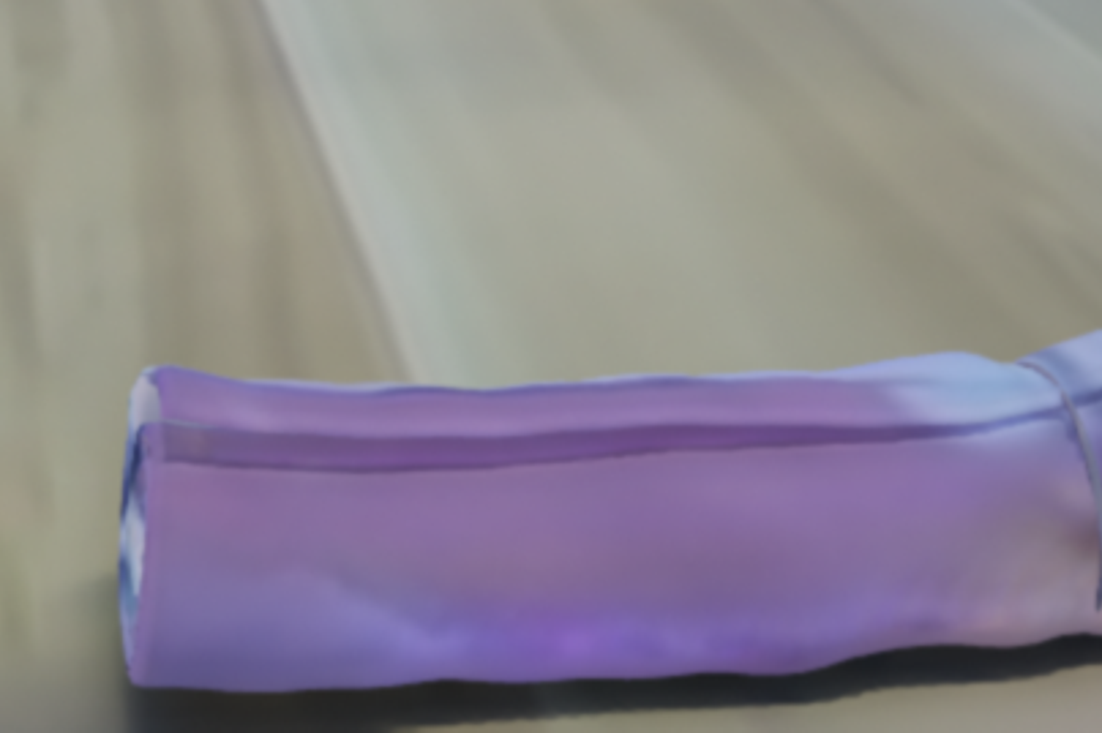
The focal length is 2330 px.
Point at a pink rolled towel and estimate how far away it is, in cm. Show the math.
Position in the image: (355, 505)
Edges: (783, 371), (809, 669)
Size in the image = √((809 − 783)² + (669 − 371)²) = 299 px
True size ≈ 3.8 cm
Distance from the camera = focal length × true size / size in the image = 2330 × 3.8 / 299 = 29.6 cm
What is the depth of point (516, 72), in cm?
51.5
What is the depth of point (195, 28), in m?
0.55
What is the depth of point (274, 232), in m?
0.44
